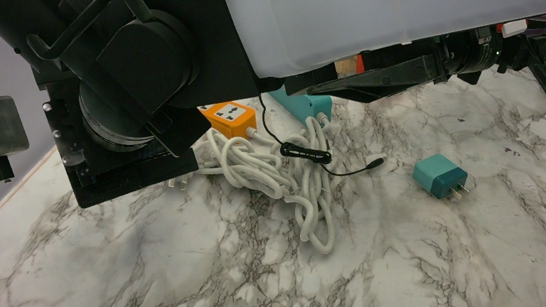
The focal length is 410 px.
- Which of these is closer to the viewer: the small teal plug @ [437, 182] or the surface at [110, 129]?
- The surface at [110, 129].
- Is the tangled white cable @ [301, 173] less than 90 centimeters out from the lens? True or false?
- True.
- Camera-wise, the surface at [147, 13] or the surface at [111, 86], which is closer?
- The surface at [147, 13].
- What's the range from the camera to the surface at [166, 156] in cm?
- 35.3 centimeters.
- From where this photo was taken, how far away is the surface at [255, 219] in cm?
- 45.6 centimeters.
- The surface at [121, 274] — depth in cm?
- 40.5 centimeters.
- Range to the surface at [382, 295] in cm?
- 37.6 centimeters.
